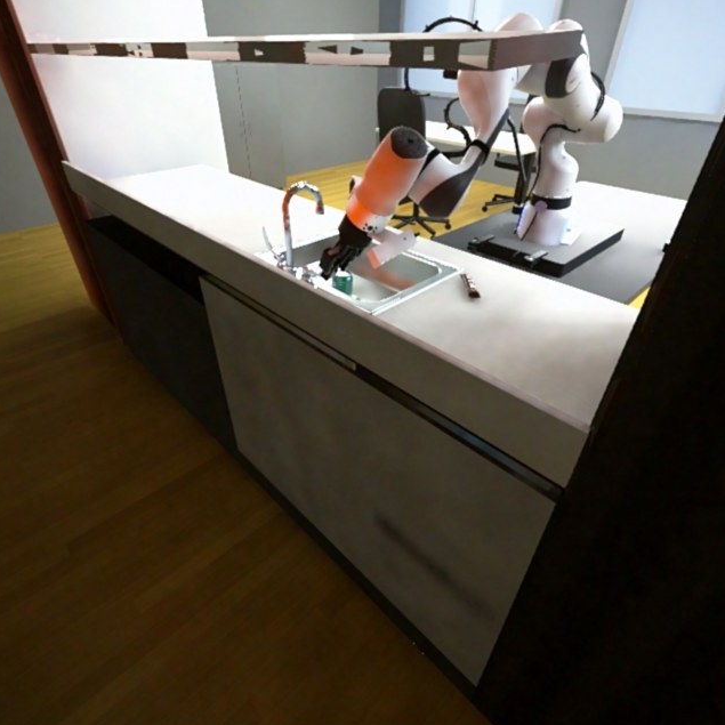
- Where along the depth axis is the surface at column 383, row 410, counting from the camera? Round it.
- 3 ft
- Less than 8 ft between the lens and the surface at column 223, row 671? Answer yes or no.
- yes
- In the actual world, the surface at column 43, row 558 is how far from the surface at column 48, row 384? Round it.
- 3 ft
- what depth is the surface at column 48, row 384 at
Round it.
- 7 ft
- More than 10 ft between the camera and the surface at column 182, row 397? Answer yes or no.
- no
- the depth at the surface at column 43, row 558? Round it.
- 5 ft
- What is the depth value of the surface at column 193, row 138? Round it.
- 7 ft
